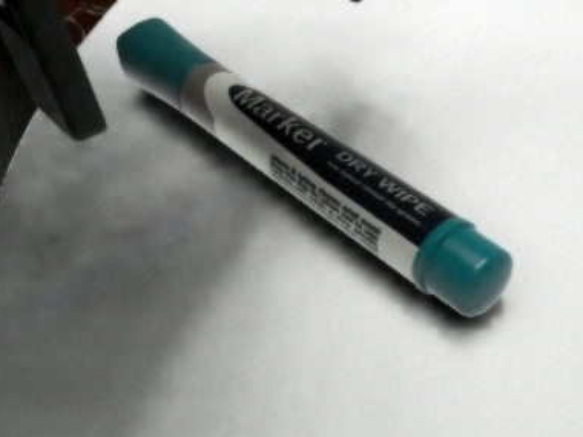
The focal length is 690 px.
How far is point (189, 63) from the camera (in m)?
0.176
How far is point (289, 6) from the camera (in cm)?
22.9
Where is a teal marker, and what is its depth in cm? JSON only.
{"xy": [206, 95], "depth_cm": 16.8}
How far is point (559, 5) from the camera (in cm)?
20.8
